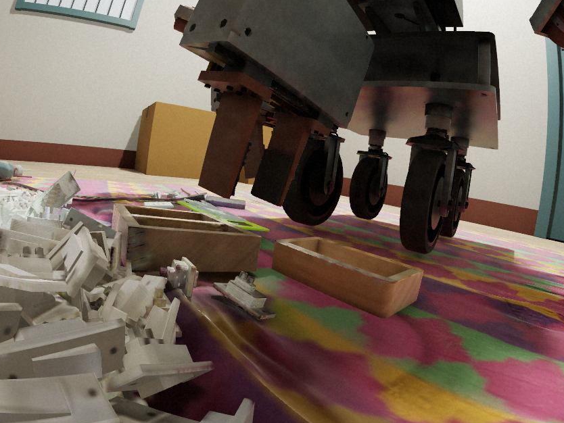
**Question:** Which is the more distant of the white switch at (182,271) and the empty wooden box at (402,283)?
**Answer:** The empty wooden box sits farther back.

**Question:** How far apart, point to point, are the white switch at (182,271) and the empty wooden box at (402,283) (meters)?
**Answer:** About 0.197 m, straight-line.

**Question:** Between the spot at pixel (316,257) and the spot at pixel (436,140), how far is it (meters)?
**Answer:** About 0.308 m.

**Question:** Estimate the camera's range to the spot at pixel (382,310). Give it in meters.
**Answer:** It's roughly 0.267 m from the lens.

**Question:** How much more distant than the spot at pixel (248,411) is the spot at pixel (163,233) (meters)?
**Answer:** Something like 0.185 m.

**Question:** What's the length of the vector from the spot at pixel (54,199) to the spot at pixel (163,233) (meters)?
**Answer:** Somewhere around 0.119 m.

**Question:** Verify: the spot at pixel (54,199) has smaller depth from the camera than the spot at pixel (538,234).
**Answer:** yes

